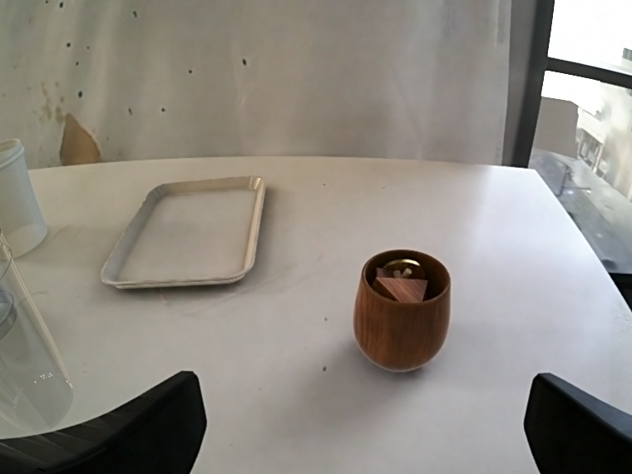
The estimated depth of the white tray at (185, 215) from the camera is 53.9 centimeters.
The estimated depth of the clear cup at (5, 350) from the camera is 21.9 centimeters.
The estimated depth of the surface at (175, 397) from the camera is 10.0 centimeters.
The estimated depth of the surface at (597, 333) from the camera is 32.9 centimeters.
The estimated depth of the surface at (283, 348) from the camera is 34.5 centimeters.
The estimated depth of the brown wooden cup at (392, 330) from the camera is 27.8 centimeters.
